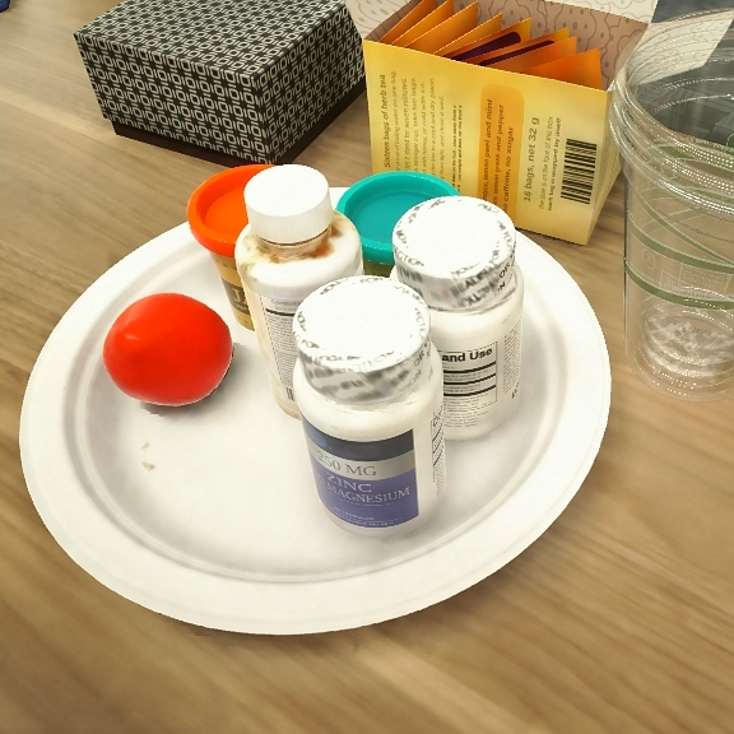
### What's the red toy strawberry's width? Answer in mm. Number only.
46

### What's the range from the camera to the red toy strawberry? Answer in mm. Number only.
277

